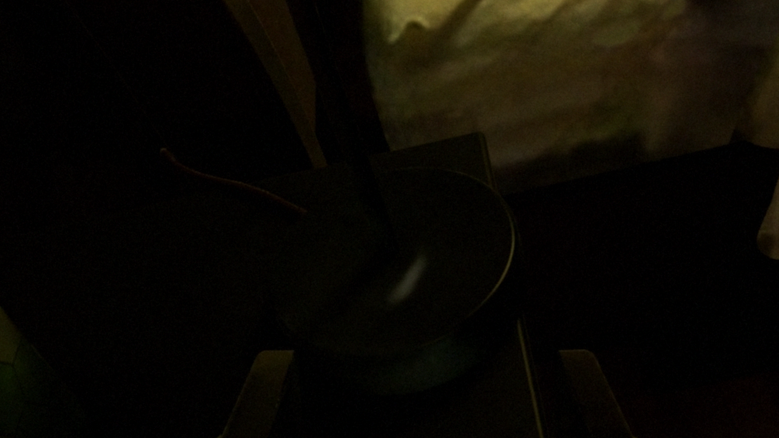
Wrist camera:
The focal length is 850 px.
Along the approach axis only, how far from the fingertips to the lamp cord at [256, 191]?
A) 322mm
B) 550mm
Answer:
A
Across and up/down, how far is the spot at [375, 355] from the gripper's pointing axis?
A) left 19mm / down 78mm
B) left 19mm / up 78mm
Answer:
A
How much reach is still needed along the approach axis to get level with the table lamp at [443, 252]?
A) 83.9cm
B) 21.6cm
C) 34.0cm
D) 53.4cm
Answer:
B
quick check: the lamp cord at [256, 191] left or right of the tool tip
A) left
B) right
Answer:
A
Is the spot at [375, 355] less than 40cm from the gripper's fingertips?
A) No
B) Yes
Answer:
B
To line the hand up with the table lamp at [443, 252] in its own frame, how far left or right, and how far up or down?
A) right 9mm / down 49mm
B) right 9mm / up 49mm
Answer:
A
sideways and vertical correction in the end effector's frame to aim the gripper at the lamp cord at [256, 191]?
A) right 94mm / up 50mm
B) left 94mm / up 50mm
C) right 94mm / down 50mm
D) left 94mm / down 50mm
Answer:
D
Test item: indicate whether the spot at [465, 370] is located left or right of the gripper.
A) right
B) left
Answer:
A
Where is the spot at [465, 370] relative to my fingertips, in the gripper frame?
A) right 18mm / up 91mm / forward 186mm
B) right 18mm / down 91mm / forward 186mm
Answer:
B
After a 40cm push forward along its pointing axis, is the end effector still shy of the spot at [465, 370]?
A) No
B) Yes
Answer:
A
